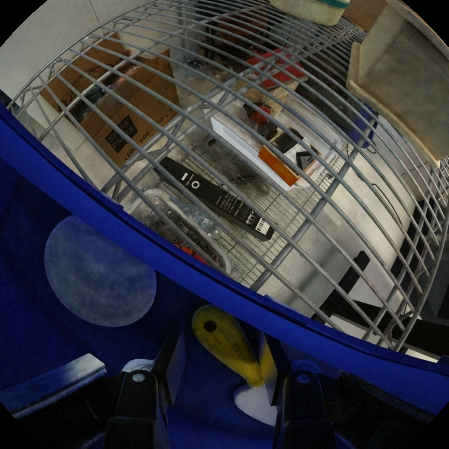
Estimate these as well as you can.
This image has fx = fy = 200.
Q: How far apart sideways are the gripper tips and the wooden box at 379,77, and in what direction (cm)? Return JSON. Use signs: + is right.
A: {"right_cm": 14.1}
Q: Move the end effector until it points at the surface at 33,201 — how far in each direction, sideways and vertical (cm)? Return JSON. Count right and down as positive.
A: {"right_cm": -14.9, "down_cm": -8.2}
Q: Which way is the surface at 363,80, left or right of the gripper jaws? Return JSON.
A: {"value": "right"}
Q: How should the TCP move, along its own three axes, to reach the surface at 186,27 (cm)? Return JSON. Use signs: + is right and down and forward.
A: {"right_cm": -4.2, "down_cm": -28.8, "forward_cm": 4.5}
